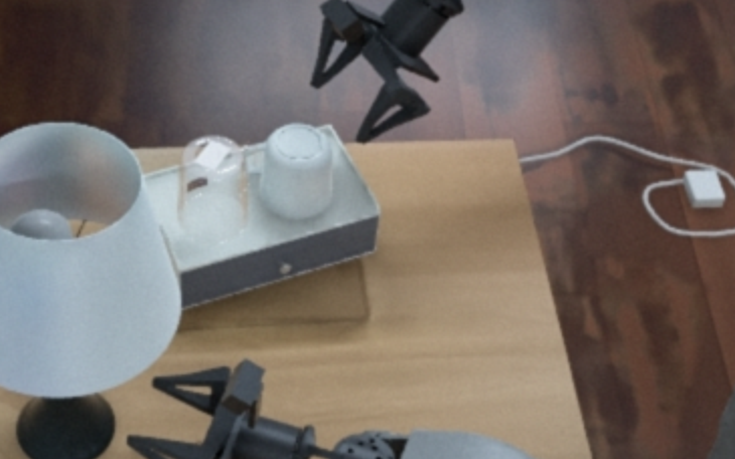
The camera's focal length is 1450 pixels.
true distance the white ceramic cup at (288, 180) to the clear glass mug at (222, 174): 0.09 metres
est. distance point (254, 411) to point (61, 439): 0.22 metres
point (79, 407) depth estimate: 1.41 metres
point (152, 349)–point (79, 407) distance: 0.18 metres
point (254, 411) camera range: 1.33 metres
